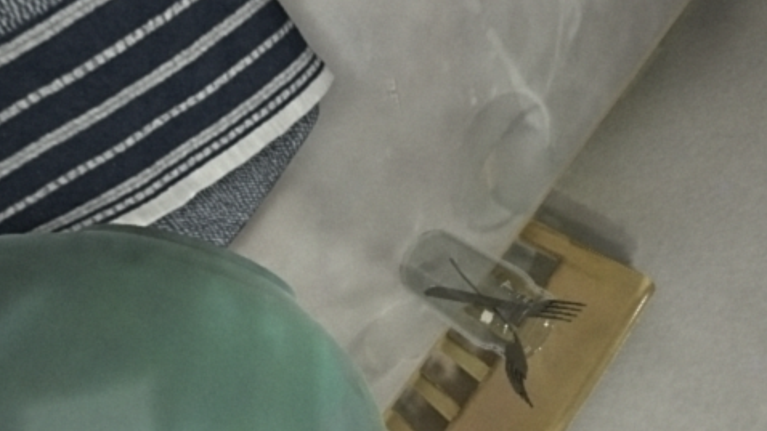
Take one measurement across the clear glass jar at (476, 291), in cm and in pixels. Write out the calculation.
True span ~ 15.0 cm
Endpoints: (412, 243), (545, 342)
Span in the image = sqrt((545 - 412)**2 + (342 - 243)**2) = 166 px
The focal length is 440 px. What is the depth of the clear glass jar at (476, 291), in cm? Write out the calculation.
Depth = focal length * true span / span in the image = 440 * 15.0 / 166 = 39.8 cm
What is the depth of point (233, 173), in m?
0.275
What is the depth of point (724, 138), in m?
0.668
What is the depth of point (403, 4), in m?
0.337
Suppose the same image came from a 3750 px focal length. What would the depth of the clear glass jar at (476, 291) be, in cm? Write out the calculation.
Depth = focal length * true span / span in the image = 3750 * 15.0 / 166 = 338.9 cm
